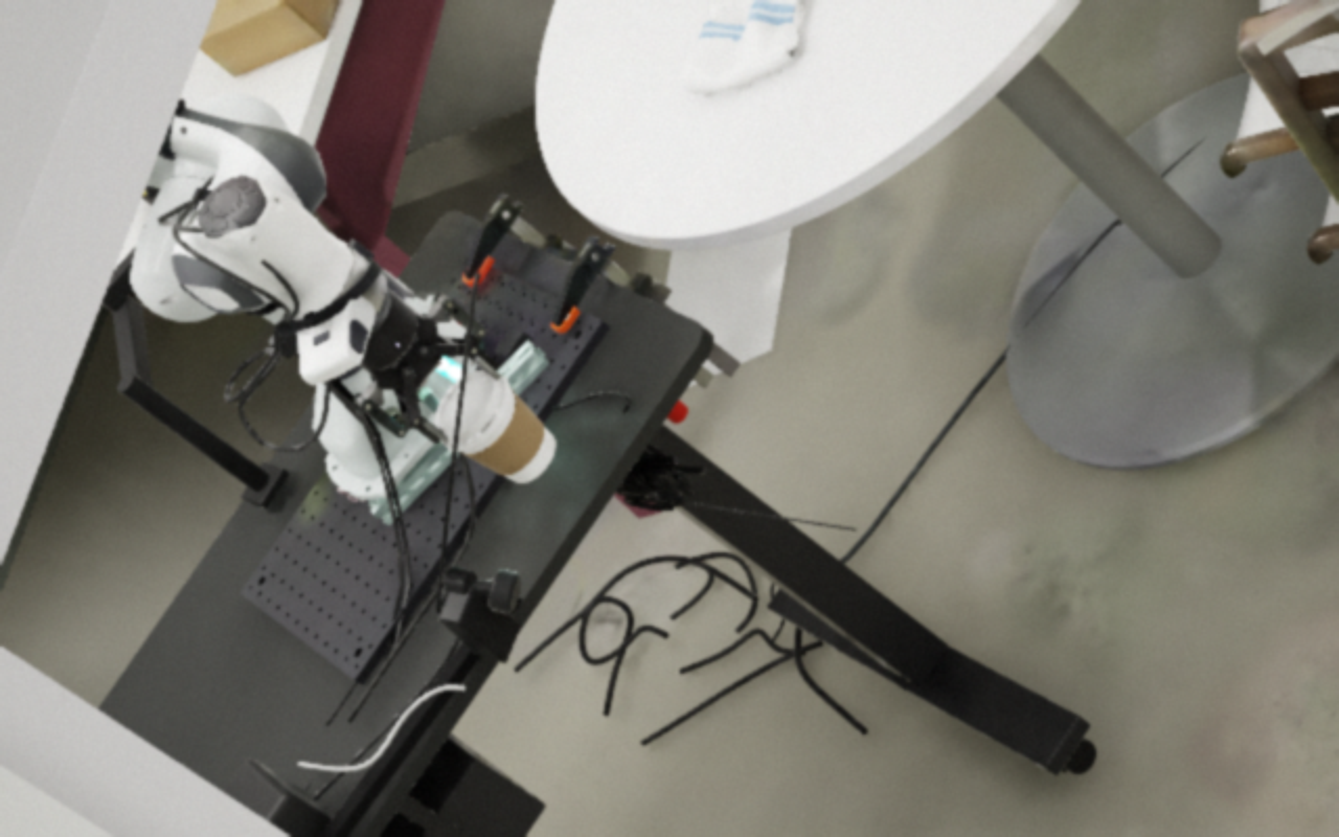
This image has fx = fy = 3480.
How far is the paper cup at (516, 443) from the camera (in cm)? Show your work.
True size ≈ 6.6 cm
Edges: (495, 470), (537, 418)
Size in the image = sqrt((537 - 495)^2 + (470 - 418)^2) = 67 px
Depth = focal length * true size / size in the image = 3480 * 6.6 / 67 = 342.8 cm
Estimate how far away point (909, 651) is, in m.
4.13
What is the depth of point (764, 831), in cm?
431.5
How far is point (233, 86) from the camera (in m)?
4.68
